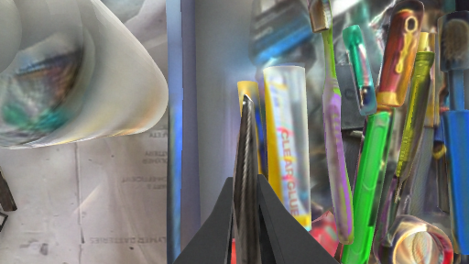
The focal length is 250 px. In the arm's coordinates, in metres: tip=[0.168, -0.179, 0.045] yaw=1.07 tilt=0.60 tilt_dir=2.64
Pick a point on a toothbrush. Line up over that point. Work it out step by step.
Toothbrush: pixel (334, 152)
Where the gripper would land: (244, 181)
Error right in the picture ≈ 0.072 m
Error up in the picture ≈ 0.010 m
Picture right, in the arm's axes = (cos(yaw), sin(yaw)) = (cos(1.07), sin(1.07)) = (0.480, 0.877)
Picture up, in the arm's axes = (-sin(yaw), cos(yaw)) = (-0.877, 0.480)
Move = error right × picture right + error up × picture up = 0.072 × (0.480, 0.877) + 0.010 × (-0.877, 0.480) = (0.026, 0.068) m
Target = tip + move = (0.168, -0.179) + (0.026, 0.068) = (0.194, -0.111) m
Distance to move = √(0.026² + 0.068²) = 0.073 m
Already lined up (within 0.02 m)? 0.073 ≥ 0.02, so no
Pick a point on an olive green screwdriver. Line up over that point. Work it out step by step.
Olive green screwdriver: pixel (416, 109)
Where the gripper would land: (244, 181)
Error right in the picture ≈ 0.134 m
Error up in the picture ≈ 0.043 m
Picture right, in the arm's axes = (cos(yaw), sin(yaw)) = (cos(1.07), sin(1.07)) = (0.480, 0.877)
Picture up, in the arm's axes = (-sin(yaw), cos(yaw)) = (-0.877, 0.480)
Move = error right × picture right + error up × picture up = 0.134 × (0.480, 0.877) + 0.043 × (-0.877, 0.480) = (0.027, 0.138) m
Target = tip + move = (0.168, -0.179) + (0.027, 0.138) = (0.195, -0.041) m
Distance to move = √(0.027² + 0.138²) = 0.141 m
Already lined up (within 0.02 m)? 0.141 ≥ 0.02, so no
